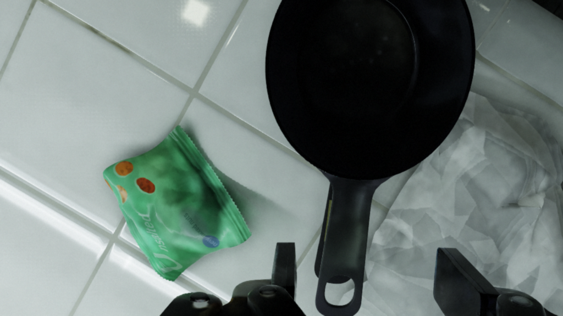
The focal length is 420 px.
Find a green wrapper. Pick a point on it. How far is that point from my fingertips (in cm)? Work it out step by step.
Where the fingertips would meet: at (362, 264), depth ≈ 16.7 cm
Green wrapper: at (152, 184), depth ≈ 24.8 cm
Forward = object depth - fingertip depth = 24.8 - 16.7 = 8.1 cm
Right of the fingertips ≈ -10.9 cm
Down from the fingertips ≈ -2.7 cm
Distance = √(forward² + right² + down²) = √(8.1² + (-10.9)² + (-2.7)²) = 13.8 cm
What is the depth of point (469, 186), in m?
0.23
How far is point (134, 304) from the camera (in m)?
0.28
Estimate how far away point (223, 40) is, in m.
0.25
